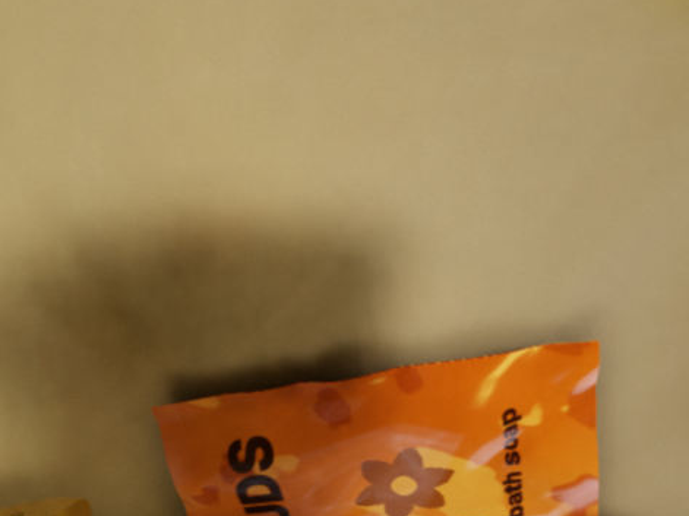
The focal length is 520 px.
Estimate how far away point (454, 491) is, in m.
0.094
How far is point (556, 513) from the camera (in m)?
0.099
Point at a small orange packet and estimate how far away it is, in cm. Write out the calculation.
Location: (502, 426)
Opposite edges: (181, 500), (596, 436)
Span in pixels = √((596 - 181)² + (500 - 436)²) = 420 px
True span ≈ 7.9 cm
Distance = focal length · true span / span in pixels = 520 · 7.9 / 420 = 9.8 cm
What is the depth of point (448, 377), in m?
0.092
